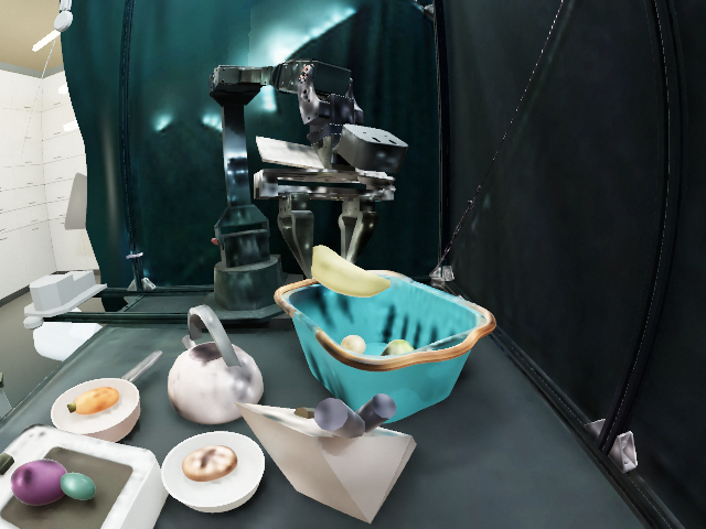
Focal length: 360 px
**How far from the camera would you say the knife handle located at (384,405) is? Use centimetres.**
~22.7 cm.

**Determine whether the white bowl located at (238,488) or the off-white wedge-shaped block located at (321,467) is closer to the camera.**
The off-white wedge-shaped block.

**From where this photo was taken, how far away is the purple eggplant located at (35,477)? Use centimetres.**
~17.0 cm.

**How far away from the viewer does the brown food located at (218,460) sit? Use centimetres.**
~29.1 cm.

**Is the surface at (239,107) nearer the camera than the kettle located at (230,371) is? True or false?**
False.

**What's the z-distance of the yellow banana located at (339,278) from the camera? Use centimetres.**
~34.0 cm.

